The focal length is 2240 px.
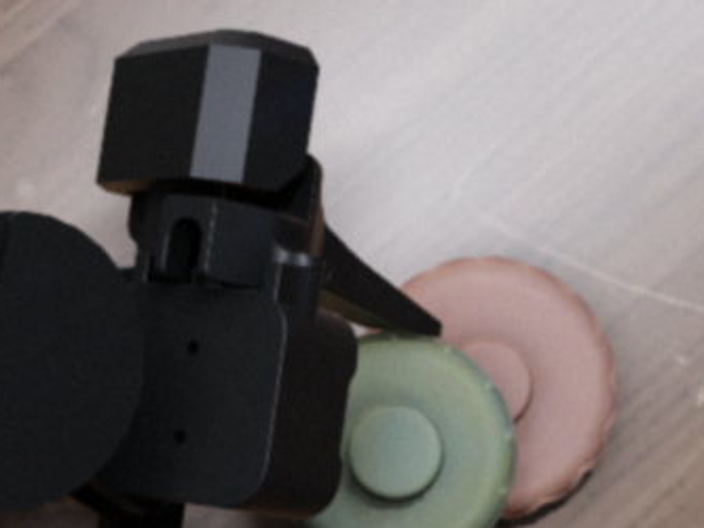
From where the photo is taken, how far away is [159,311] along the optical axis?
0.50 metres

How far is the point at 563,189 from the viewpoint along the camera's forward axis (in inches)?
26.23

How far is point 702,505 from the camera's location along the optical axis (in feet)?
2.15

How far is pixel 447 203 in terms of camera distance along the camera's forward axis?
666 millimetres

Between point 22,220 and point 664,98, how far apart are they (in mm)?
292

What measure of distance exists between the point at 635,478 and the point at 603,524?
0.02 meters

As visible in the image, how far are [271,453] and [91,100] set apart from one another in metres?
0.22

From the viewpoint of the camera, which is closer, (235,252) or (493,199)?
(235,252)

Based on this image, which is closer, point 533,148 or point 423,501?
point 423,501

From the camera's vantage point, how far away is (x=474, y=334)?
64.4 centimetres

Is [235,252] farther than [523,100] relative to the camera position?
No

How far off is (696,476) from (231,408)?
0.21 meters

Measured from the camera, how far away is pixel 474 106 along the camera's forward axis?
26.37 inches

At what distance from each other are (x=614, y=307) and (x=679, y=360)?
0.03 m

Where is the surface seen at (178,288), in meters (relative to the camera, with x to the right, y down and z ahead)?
(-0.039, 0.005, 0.501)

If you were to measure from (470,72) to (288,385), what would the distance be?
20.9 centimetres

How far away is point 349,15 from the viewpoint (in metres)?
0.67

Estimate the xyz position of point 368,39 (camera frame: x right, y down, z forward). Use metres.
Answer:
(0.005, -0.068, 0.673)

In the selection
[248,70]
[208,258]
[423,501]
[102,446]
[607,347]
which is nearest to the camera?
[102,446]

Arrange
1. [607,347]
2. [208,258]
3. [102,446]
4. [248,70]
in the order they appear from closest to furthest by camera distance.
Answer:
[102,446] < [208,258] < [248,70] < [607,347]

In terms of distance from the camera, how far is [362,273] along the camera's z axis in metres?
0.59

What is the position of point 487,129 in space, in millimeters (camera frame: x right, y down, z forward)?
(40, -40, 669)

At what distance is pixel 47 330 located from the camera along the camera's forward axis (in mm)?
429
